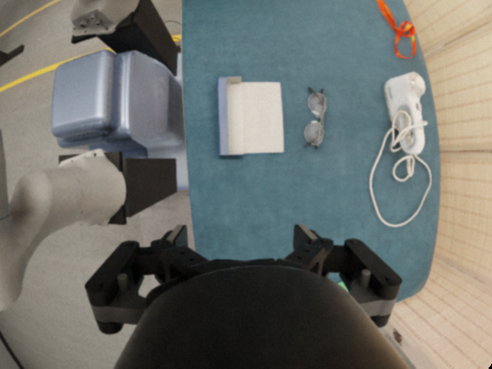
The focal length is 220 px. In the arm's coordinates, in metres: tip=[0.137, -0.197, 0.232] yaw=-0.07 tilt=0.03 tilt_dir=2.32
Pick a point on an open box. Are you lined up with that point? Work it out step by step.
Open box: pixel (258, 132)
Spot straight below the gripper: (239, 188)
Offset right in the image ~ 0.040 m
Offset up in the image ~ 0.119 m
Image right, in the arm's axes = (cos(yaw), sin(yaw)) = (cos(-0.07), sin(-0.07)) = (0.998, -0.070)
Image up, in the arm's axes = (-sin(yaw), cos(yaw)) = (0.070, 0.998)
Move = offset right * image right + offset up * image up = 0.040 * (0.998, -0.070) + 0.119 * (0.070, 0.998) = (0.048, 0.116) m
Target = tip + move = (0.137, -0.197) + (0.048, 0.116) = (0.185, -0.081) m
Length of the move = sqrt(0.048**2 + 0.116**2) = 0.126 m
Lined up (within 0.02 m)? 0.126 >= 0.02, so no
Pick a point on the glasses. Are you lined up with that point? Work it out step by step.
Glasses: pixel (315, 103)
Spot straight below the gripper: (239, 188)
Offset right in the image ~ 0.168 m
Offset up in the image ~ 0.186 m
Image right, in the arm's axes = (cos(yaw), sin(yaw)) = (cos(-0.07), sin(-0.07)) = (0.998, -0.070)
Image up, in the arm's axes = (-sin(yaw), cos(yaw)) = (0.070, 0.998)
Move = offset right * image right + offset up * image up = 0.168 * (0.998, -0.070) + 0.186 * (0.070, 0.998) = (0.181, 0.174) m
Target = tip + move = (0.137, -0.197) + (0.181, 0.174) = (0.318, -0.023) m
Length of the move = sqrt(0.181**2 + 0.174**2) = 0.251 m
Lined up (within 0.02 m)? 0.251 >= 0.02, so no
